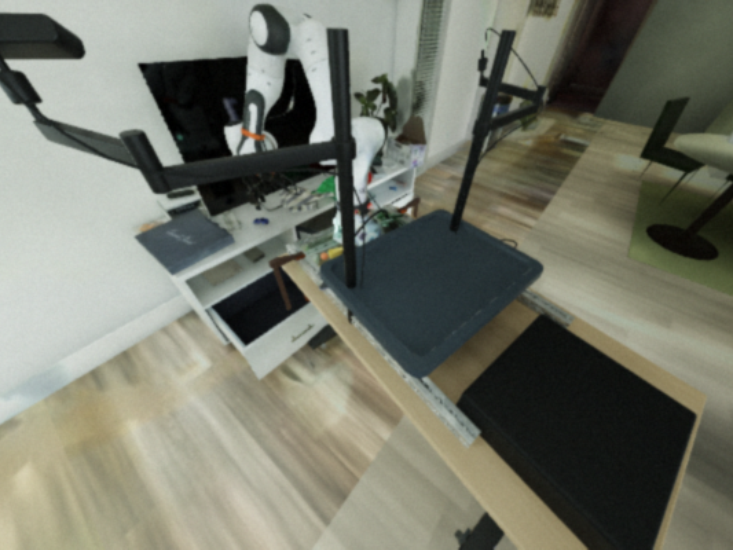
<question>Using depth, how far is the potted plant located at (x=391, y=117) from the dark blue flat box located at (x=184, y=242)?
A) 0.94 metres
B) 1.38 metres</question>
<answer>B)</answer>
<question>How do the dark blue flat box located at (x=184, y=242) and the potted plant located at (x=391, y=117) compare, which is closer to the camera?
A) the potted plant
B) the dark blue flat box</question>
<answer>B)</answer>
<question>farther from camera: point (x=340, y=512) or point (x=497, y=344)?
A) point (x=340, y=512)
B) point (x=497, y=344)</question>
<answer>A)</answer>
